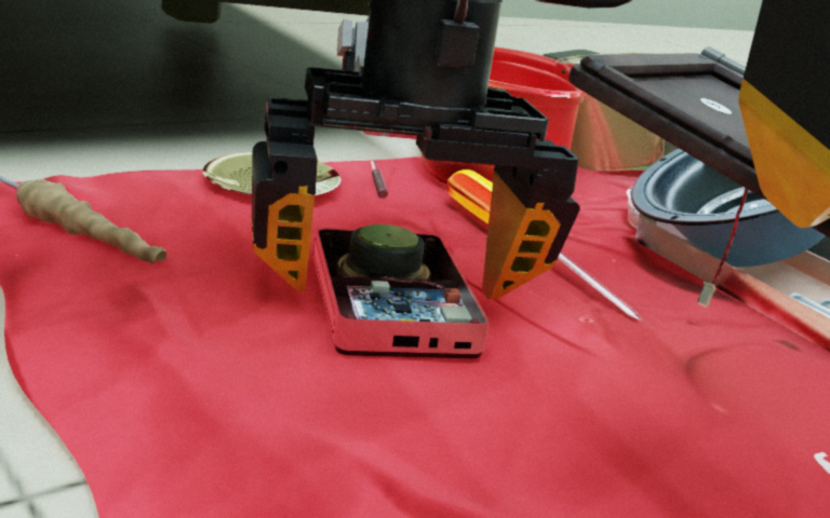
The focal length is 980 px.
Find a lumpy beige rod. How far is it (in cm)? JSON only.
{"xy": [62, 205], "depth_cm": 50.8}
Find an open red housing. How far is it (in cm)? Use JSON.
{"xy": [426, 324], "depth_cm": 42.7}
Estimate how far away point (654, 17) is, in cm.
169.3
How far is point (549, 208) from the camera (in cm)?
44.6
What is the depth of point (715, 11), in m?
1.754
